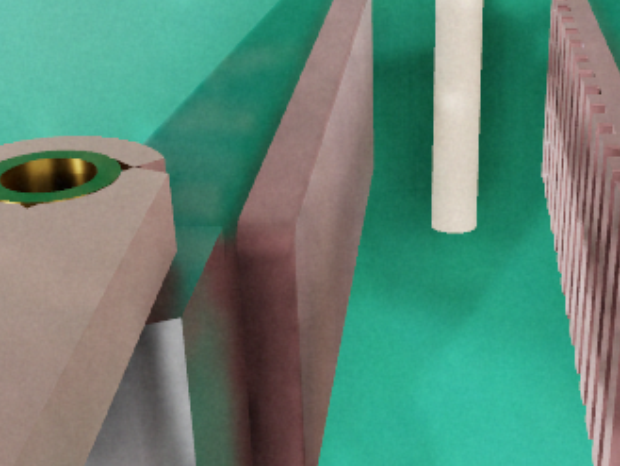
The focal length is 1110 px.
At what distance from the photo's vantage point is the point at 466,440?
0.137m

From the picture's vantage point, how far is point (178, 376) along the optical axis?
0.158 feet

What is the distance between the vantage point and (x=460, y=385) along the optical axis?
13.6cm

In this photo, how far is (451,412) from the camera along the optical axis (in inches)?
5.38

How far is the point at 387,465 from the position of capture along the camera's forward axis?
140 millimetres

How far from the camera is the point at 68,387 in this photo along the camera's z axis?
0.036m

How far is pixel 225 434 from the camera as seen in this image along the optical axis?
5.7 cm

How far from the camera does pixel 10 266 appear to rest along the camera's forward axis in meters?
0.042
